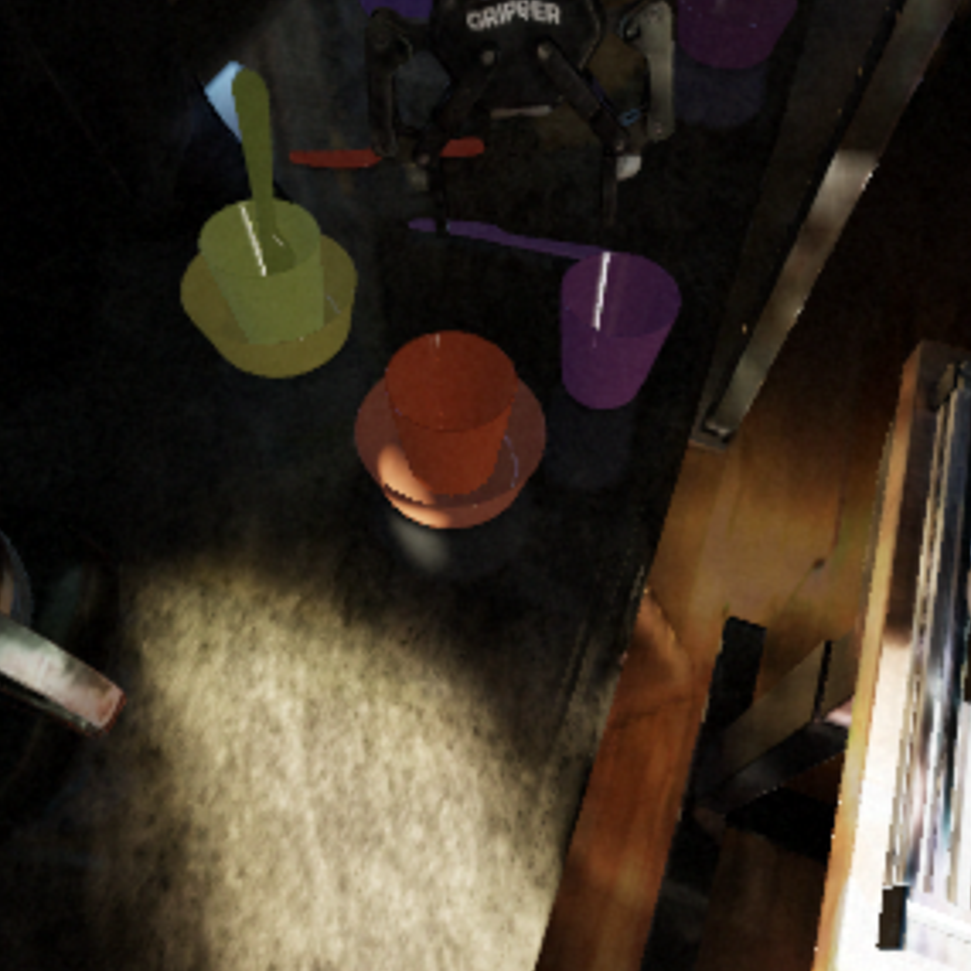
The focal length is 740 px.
* **the purple cup at pixel column 601, row 301 span across:** 7 centimetres.
* **object width the orange cup at pixel column 448, row 437:** 8 centimetres.
* **the purple cup at pixel column 601, row 301 major axis length:** 10 centimetres.
* **depth to the green cup at pixel column 281, row 298:** 48 centimetres.
* **the green cup at pixel column 281, row 298 to the orange cup at pixel column 448, row 437 straight line:** 17 centimetres.
* **camera-to-purple bowl at pixel column 754, row 5 distance:** 77 centimetres.
* **the orange cup at pixel column 448, row 437/the purple cup at pixel column 601, row 301 farther from lens:** The purple cup.
